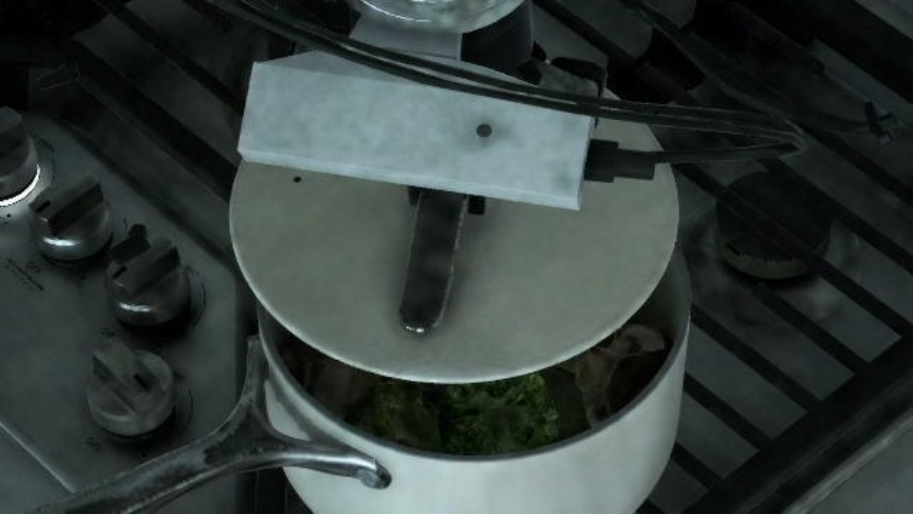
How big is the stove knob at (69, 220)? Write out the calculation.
Physical size ≈ 4.4 cm
Endpoints: (34, 242), (106, 198)
Size in the image = √((106 - 34)² + (242 - 198)²) = 84 px
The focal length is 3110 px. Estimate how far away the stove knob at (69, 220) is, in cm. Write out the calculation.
Depth = focal length × physical size / size in the image = 3110 × 4.4 / 84 = 162.9 cm
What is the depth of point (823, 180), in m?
1.716
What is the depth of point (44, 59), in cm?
169.4
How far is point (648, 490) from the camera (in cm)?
145.1
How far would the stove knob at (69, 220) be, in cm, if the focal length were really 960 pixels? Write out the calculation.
Depth = focal length × physical size / size in the image = 960 × 4.4 / 84 = 50.3 cm
